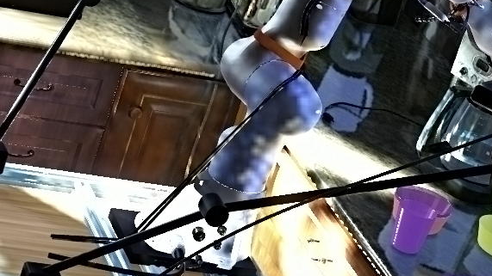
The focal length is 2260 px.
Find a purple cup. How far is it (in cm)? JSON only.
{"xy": [407, 221], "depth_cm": 429.9}
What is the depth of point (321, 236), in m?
4.557
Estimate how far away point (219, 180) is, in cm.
414.4
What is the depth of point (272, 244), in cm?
475.9
